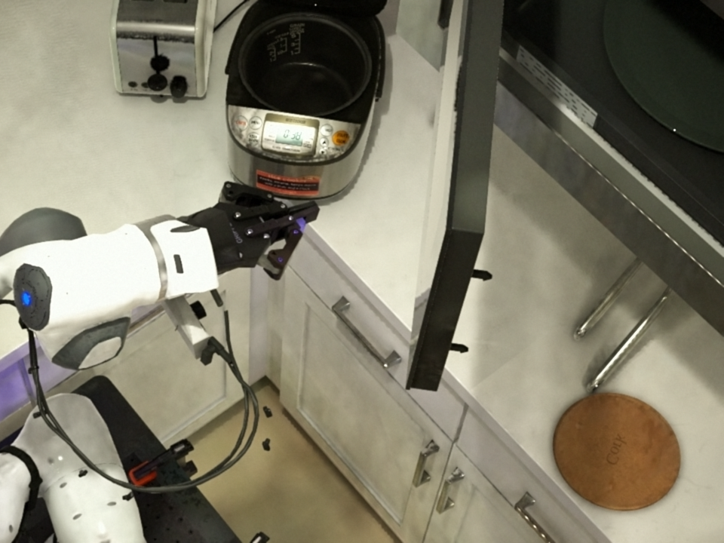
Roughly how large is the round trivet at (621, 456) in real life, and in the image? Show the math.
True span ≈ 18.5 cm
Edge pixels: (570, 405), (662, 497)
Span in pixels = √((662 − 570)² + (497 − 405)²) = 130 px
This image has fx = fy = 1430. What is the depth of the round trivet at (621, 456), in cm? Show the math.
Distance = focal length × true span ÷ span in pixels = 1430 × 18.5 ÷ 130 = 203.5 cm
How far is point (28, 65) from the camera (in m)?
2.472
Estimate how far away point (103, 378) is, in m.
2.374
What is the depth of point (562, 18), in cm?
171.2
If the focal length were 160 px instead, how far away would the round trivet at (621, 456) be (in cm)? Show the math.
Distance = focal length × true span ÷ span in pixels = 160 × 18.5 ÷ 130 = 22.8 cm
